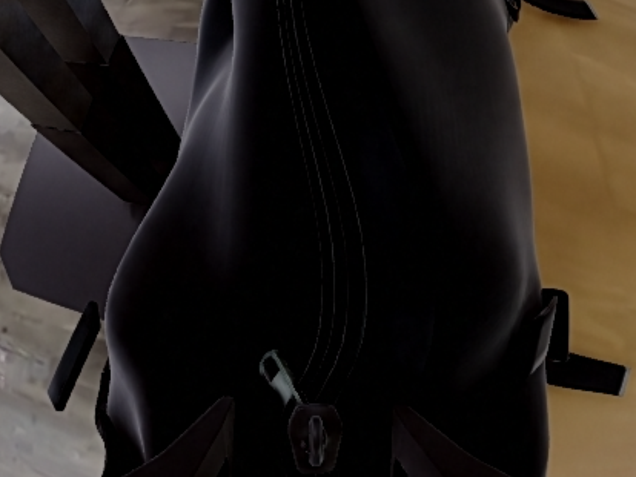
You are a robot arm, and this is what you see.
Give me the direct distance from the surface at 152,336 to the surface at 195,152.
Around 3.4 inches.
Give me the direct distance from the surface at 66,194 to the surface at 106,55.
Around 17.0 inches.
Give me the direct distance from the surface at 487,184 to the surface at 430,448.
Around 3.9 inches.
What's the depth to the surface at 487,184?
Around 5.6 inches.
